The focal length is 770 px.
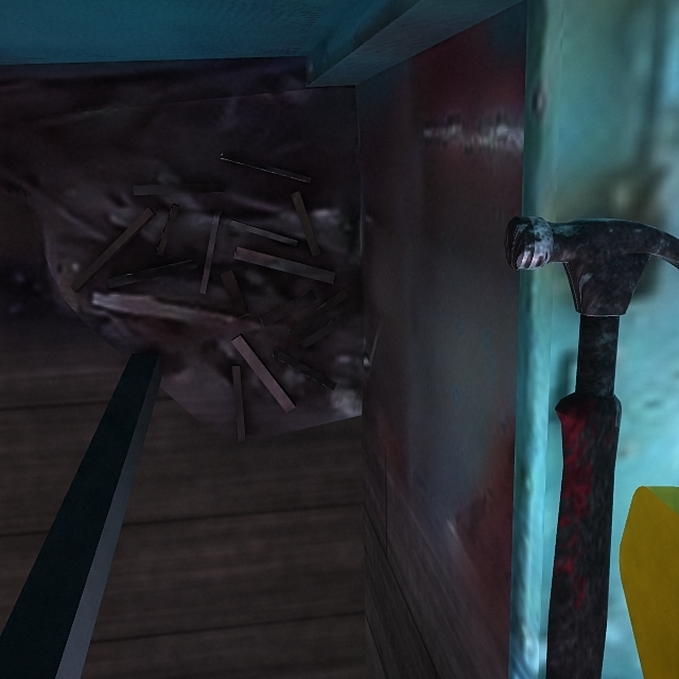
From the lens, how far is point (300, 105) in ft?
3.802

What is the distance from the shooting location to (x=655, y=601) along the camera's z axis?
0.090 m

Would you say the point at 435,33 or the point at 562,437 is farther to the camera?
the point at 435,33

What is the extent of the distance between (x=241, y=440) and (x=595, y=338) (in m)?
0.892

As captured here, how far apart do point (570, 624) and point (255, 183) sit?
81.9 cm

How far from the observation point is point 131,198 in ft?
3.681

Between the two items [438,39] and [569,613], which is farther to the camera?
[438,39]

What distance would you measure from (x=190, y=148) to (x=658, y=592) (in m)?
1.101

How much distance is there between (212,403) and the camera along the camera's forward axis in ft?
4.045

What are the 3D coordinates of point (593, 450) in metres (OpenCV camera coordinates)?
(0.144, 0.063, 0.436)

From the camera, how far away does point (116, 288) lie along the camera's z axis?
113.9 centimetres

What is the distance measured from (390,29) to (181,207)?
22.50 inches

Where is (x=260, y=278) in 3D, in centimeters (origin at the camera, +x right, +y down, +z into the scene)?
(-12.0, -9.3, 117.2)

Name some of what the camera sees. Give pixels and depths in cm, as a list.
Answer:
- wood slat [293,176]: 114.1 cm

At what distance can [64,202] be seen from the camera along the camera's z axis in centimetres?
112.2

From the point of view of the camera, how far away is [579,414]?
1.414ft

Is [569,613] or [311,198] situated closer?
[569,613]

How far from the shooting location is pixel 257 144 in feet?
3.717
